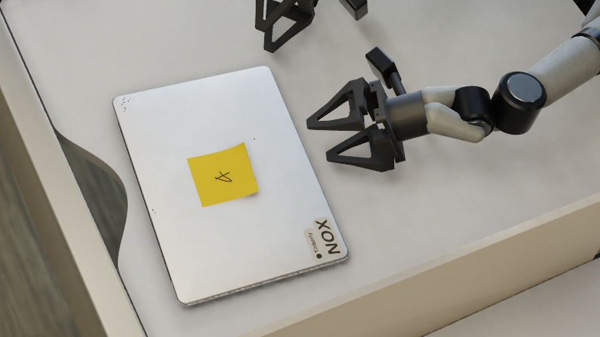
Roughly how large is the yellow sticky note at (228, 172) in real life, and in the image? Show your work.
Actual span ~ 7.4 cm
Endpoints: (194, 183), (251, 166)
Span in the image = sqrt((251 - 194)**2 + (183 - 166)**2) = 59 px
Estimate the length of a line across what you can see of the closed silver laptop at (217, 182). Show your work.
Actual span ~ 21.9 cm
Endpoints: (145, 206), (306, 153)
Span in the image = sqrt((306 - 145)**2 + (206 - 153)**2) = 169 px
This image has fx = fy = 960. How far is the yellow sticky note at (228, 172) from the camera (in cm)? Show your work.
Depth = focal length * actual span / span in the image = 960 * 7.4 / 59 = 120.4 cm
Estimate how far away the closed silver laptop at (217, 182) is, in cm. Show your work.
Depth = focal length * actual span / span in the image = 960 * 21.9 / 169 = 124.4 cm
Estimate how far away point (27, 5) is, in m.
1.347
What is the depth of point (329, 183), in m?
1.285
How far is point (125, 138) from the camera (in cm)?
124.8
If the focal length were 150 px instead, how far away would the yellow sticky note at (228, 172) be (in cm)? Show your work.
Depth = focal length * actual span / span in the image = 150 * 7.4 / 59 = 18.8 cm
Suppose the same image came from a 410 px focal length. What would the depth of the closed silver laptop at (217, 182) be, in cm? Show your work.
Depth = focal length * actual span / span in the image = 410 * 21.9 / 169 = 53.1 cm
